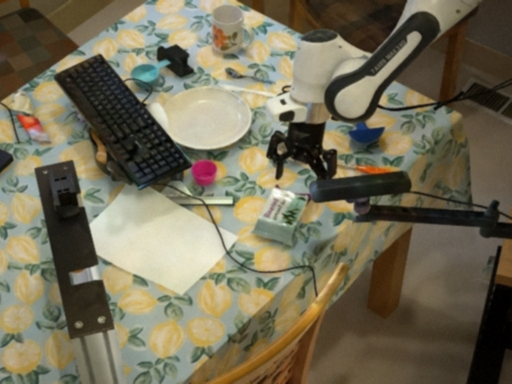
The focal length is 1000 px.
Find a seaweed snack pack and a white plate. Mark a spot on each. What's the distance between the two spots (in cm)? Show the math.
Seaweed snack pack: pixel (285, 217), depth: about 215.1 cm
White plate: pixel (188, 115), depth: about 243.5 cm
Offset in the image plane: about 31.6 cm
Depth offset = 243.5 - 215.1 = 28.4 cm
Distance = sqrt(offset in the image plane^2 + depth offset^2) = sqrt(31.6^2 + 28.4^2) = 42.5 cm
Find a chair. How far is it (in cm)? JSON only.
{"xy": [298, 370], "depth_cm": 213.1}
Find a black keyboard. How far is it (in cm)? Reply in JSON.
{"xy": [130, 133], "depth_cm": 226.4}
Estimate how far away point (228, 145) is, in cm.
236.6
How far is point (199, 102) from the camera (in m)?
2.459
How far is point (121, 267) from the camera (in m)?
2.130
